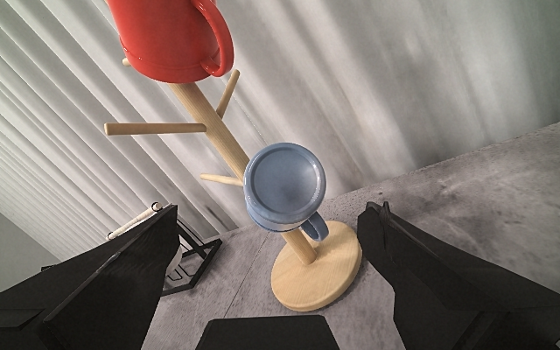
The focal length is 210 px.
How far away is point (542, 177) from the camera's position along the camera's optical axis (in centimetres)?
20.6

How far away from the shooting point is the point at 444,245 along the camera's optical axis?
7.8cm

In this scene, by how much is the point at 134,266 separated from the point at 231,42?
136 mm

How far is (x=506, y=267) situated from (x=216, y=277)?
1.347 feet

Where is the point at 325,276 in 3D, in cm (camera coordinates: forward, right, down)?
(24.4, 5.1, 11.5)

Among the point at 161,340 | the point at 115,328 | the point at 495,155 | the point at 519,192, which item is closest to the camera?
the point at 115,328

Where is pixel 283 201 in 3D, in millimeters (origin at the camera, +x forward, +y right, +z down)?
(156, 2, 19)

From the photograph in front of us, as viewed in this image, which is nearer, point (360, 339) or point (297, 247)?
point (360, 339)

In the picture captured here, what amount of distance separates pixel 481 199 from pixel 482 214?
2.3 cm

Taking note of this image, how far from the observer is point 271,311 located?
0.269 m

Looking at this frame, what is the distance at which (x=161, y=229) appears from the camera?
0.309ft

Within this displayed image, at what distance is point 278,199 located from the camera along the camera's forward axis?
0.514 feet

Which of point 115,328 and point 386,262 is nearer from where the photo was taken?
point 115,328

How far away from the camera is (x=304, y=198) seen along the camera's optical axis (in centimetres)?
15.9

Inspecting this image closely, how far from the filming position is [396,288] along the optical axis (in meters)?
0.087

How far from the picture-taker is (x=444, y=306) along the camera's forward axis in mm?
64
